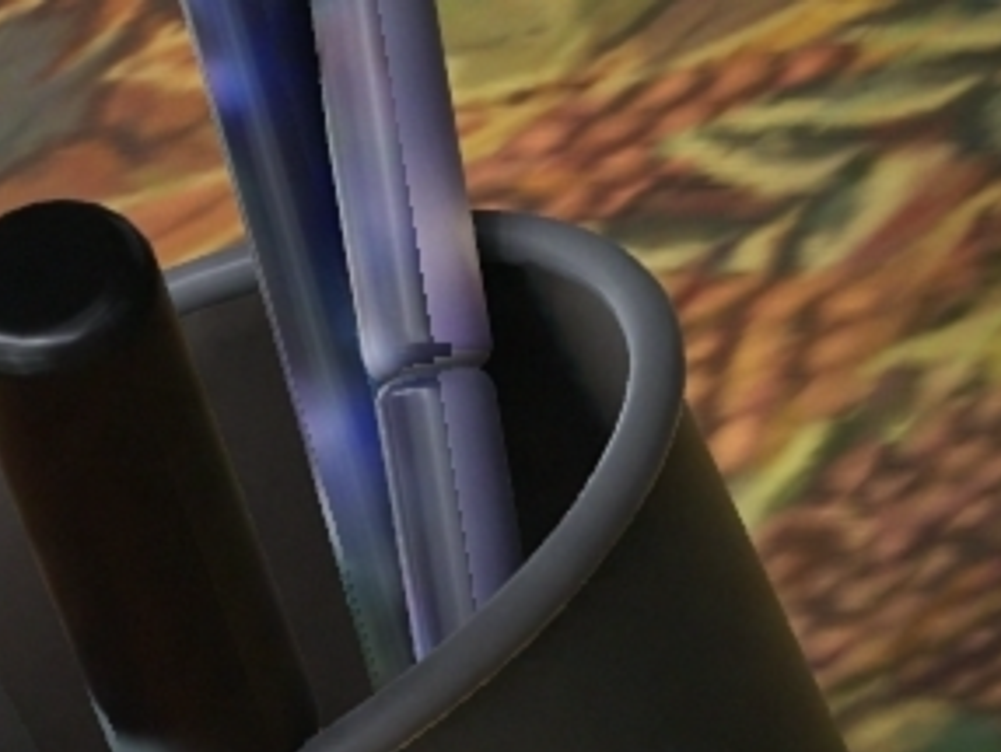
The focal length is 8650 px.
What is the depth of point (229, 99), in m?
0.600
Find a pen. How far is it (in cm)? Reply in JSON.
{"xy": [390, 145], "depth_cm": 59.6}
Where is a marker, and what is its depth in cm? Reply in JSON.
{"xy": [183, 529], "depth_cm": 52.6}
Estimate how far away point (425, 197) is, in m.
0.595
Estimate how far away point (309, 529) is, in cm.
62.6
